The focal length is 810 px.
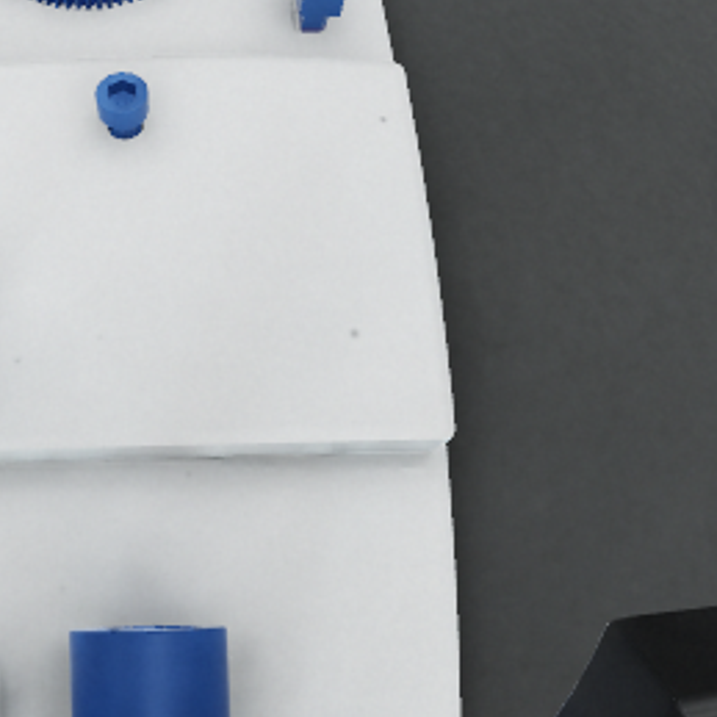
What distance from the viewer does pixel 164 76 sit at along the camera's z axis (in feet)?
0.657

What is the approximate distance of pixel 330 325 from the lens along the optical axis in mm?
189

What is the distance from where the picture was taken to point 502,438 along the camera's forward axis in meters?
0.212

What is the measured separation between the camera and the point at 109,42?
0.709 feet

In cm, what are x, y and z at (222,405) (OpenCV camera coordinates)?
(-3.0, 1.0, 17.7)

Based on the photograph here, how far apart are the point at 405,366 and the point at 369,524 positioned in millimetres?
38

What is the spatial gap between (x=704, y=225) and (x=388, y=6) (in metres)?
0.123

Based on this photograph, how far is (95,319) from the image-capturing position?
0.579 ft

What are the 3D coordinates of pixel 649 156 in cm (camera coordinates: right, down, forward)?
(9.8, -6.7, 25.4)

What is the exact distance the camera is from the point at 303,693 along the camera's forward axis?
0.575 feet

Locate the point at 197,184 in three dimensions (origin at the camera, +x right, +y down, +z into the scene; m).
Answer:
(-0.038, -0.043, 0.192)

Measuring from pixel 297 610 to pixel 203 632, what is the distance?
0.037 m

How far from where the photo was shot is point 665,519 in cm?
21.7

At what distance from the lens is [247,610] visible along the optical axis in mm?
178

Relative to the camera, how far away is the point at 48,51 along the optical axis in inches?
8.32
